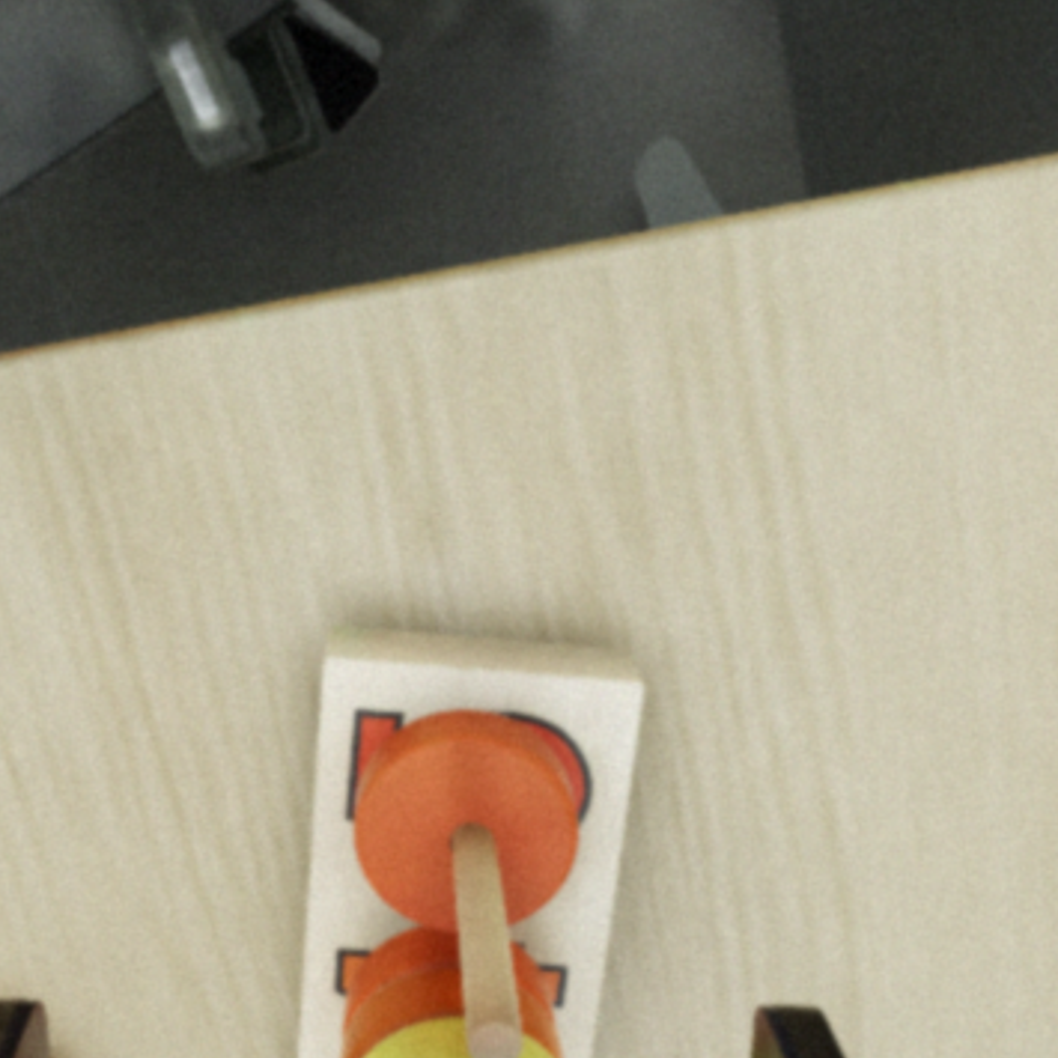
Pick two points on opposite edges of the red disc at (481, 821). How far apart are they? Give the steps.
Physical span ≈ 3.6 cm
Edges: (354, 821), (578, 821)
Apparent span = 578 - 354 = 224 px
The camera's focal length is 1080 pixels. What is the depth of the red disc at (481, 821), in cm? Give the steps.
Depth = focal length · physical span / apparent span = 1080 · 3.6 / 224 = 17.4 cm
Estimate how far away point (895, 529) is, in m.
0.184
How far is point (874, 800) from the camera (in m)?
0.197
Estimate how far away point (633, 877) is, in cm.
20.1
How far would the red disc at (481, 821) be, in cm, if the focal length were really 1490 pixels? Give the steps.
Depth = focal length · physical span / apparent span = 1490 · 3.6 / 224 = 23.9 cm
